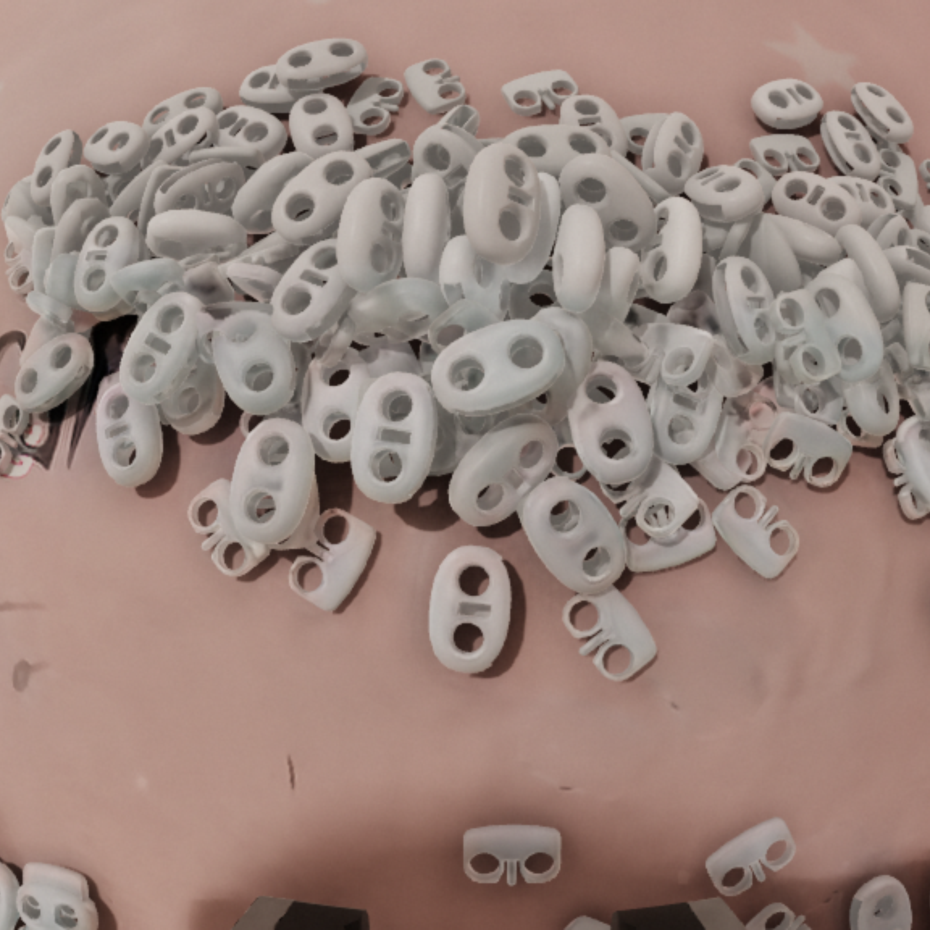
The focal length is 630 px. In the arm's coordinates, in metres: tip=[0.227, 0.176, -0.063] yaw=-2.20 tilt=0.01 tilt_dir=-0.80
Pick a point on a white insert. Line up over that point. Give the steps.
White insert: at (515, 850)
Going straight down, the gripper lands at: (490, 861)
Offset right in the image ≈ 0.005 m
Offset up in the image ≈ 0.004 m
Image right, in the arm's axes = (cos(yaw), sin(yaw)) = (cos(-2.20), sin(-2.20)) = (-0.589, -0.808)
Image up, in the arm's axes = (-sin(yaw), cos(yaw)) = (0.808, -0.589)
Move = offset right * image right + offset up * image up = 0.005 * (-0.589, -0.808) + 0.004 * (0.808, -0.589) = (0.000, -0.006) m
Target = tip + move = (0.227, 0.176) + (0.000, -0.006) = (0.227, 0.170) m
Length of the move = sqrt(0.000^2 + (-0.006)^2) = 0.006 m
Lined up to begin with (within 0.02 m)? 0.006 < 0.02, so yes
